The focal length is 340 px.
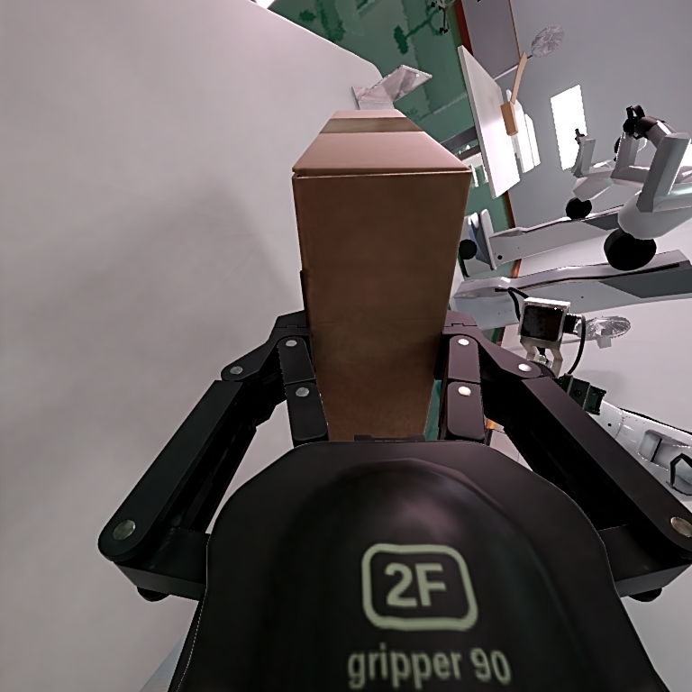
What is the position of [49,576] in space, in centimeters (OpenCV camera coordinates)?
(-19.5, 15.2, 22.3)

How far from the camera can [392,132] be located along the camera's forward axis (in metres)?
0.162

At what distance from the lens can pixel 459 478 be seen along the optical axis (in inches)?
2.87

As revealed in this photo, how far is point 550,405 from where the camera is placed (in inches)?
3.70

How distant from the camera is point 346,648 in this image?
0.145 feet

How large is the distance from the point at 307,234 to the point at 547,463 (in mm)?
101

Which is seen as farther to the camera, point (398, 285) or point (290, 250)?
point (290, 250)

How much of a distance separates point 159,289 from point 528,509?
1.073 ft

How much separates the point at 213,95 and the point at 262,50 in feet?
0.493

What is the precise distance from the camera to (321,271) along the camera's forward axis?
0.116 metres

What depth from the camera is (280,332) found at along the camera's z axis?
128mm

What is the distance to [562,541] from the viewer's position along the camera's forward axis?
62 millimetres

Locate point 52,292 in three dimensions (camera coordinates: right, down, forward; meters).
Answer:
(-0.212, -0.039, 0.245)

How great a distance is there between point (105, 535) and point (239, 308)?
0.326 m

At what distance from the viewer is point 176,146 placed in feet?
1.119

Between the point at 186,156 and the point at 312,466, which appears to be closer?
the point at 312,466

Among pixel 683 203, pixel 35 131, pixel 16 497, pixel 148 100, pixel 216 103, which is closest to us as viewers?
pixel 16 497
